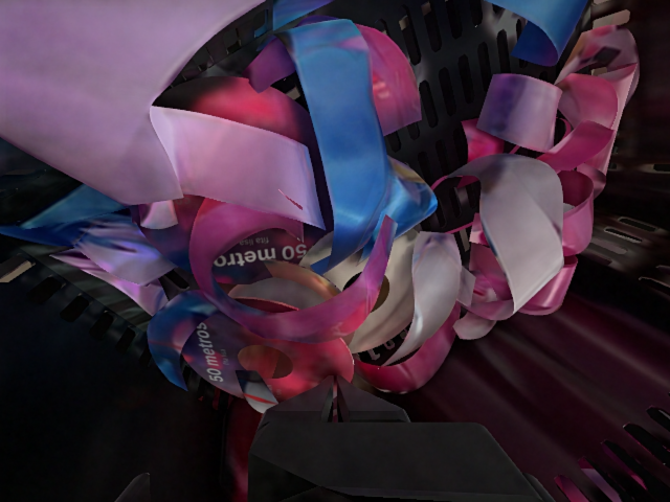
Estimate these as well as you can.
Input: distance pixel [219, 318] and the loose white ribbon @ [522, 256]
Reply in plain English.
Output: Roughly 163 mm.
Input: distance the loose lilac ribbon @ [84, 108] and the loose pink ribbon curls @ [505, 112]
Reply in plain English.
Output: Roughly 177 mm.
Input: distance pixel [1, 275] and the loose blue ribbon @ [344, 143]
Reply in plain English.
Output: Roughly 197 mm.
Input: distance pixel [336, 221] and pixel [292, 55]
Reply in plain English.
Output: Roughly 64 mm.
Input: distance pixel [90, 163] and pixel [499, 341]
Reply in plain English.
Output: Roughly 242 mm.
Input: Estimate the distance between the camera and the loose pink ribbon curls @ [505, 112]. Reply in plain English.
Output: Maybe 138 mm.
